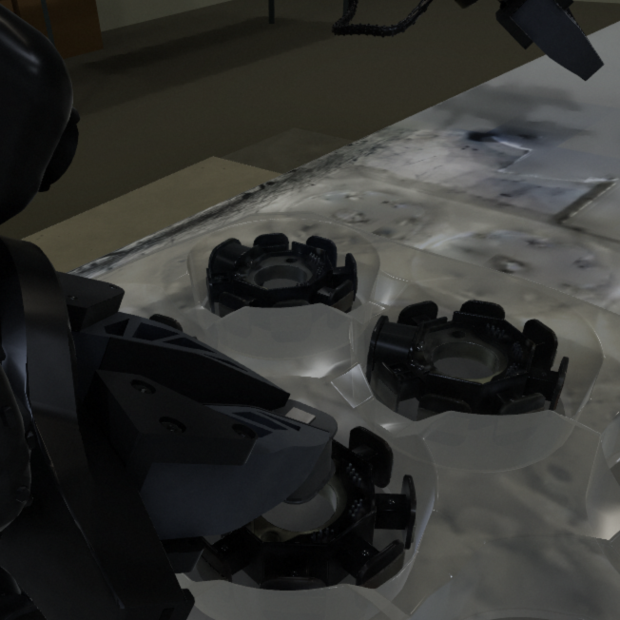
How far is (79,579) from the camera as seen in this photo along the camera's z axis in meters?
0.100

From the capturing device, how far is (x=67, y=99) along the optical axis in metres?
0.118

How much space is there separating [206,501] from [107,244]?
199.7 cm

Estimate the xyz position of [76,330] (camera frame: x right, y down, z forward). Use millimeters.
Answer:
(-63, 5, 172)

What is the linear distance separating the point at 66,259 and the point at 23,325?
196.6 centimetres

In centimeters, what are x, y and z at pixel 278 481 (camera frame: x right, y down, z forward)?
(-0.8, 4.6, 17.1)

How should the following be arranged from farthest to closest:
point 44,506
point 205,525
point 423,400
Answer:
point 423,400 → point 205,525 → point 44,506

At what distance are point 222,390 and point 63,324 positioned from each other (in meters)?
0.087

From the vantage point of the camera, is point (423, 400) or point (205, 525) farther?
point (423, 400)

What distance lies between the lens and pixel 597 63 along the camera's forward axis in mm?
570

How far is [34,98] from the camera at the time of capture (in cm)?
11.2

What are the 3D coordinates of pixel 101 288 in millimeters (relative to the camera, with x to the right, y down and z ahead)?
(-61, -6, 192)

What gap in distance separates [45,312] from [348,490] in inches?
5.68

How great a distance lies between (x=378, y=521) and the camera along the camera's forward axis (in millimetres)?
234

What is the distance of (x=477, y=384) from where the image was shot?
283 mm

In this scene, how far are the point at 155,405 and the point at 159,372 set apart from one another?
0.057m

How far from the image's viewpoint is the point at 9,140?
0.367ft

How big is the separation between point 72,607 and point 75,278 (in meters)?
0.111

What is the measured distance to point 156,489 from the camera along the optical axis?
0.136 m

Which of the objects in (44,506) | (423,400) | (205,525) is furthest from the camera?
(423,400)

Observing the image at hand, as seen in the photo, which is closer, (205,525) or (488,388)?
(205,525)

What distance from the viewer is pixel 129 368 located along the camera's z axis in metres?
0.186
